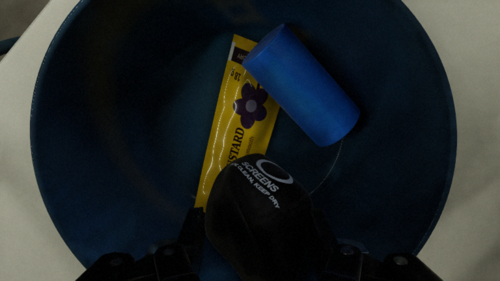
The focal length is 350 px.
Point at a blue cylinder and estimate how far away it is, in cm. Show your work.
Position in the image: (290, 90)
Endpoints: (260, 40), (344, 136)
Size in the image = √((344 - 260)² + (136 - 40)²) = 128 px
Real size ≈ 6.3 cm
Depth = focal length × real size / size in the image = 350 × 6.3 / 128 = 17.2 cm
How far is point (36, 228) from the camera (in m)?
0.230
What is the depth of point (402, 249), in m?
0.164
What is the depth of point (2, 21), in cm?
100.6
